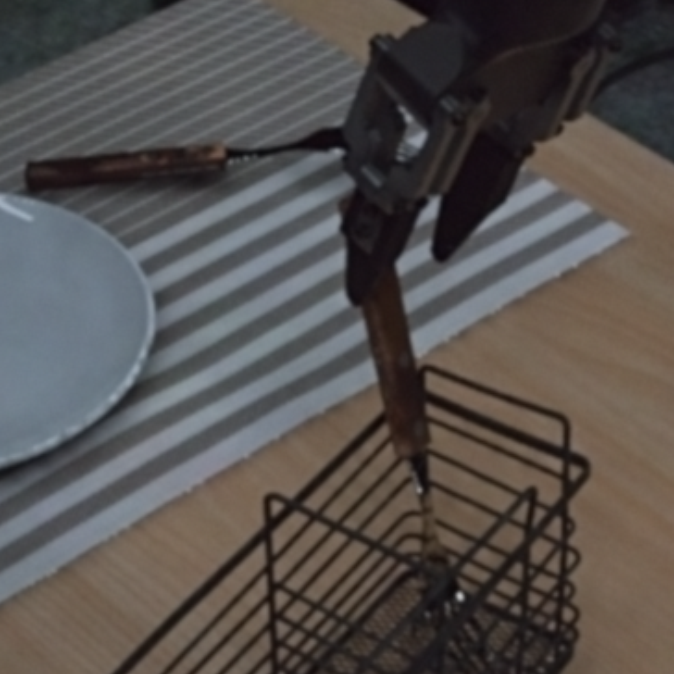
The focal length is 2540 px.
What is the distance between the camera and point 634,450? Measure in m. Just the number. 1.104
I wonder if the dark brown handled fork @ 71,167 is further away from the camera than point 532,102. Yes
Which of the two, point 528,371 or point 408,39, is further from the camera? point 528,371
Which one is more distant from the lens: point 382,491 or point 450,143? point 382,491
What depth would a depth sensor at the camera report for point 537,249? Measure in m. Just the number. 1.209
